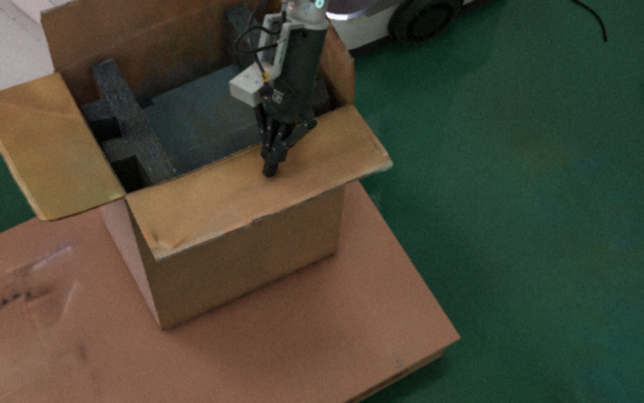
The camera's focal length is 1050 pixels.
**Question:** Is it point column 83, row 60 or point column 551, row 82 that's farther from the camera? Reply in plain English.
**Answer:** Point column 551, row 82 lies farther out.

**Question:** What is the distance between point column 551, row 82 and point column 103, row 192, measured point to point? Reply in plain English.
**Answer:** About 1.35 m apart.

**Question:** Tell me which of point column 103, row 192 and point column 583, row 300 sits nearer to the lens. Reply in plain English.
**Answer:** Point column 103, row 192, by the look of it.

**Question:** Pick the farther one: point column 136, row 85 or point column 518, row 252. Reply in plain English.
**Answer:** Point column 518, row 252 sits farther back.

**Question:** What is the distance between the camera and point column 281, row 26? Reply in plain English.
**Answer:** That's 1.43 m.

**Question:** Next, the distance between point column 518, row 252 and point column 281, row 26. Reply in plain English.
**Answer:** Around 1.09 m.

**Question:** how far away is point column 136, row 85 from point column 83, row 60
Reply in plain English.
**Answer:** Close to 0.15 m.

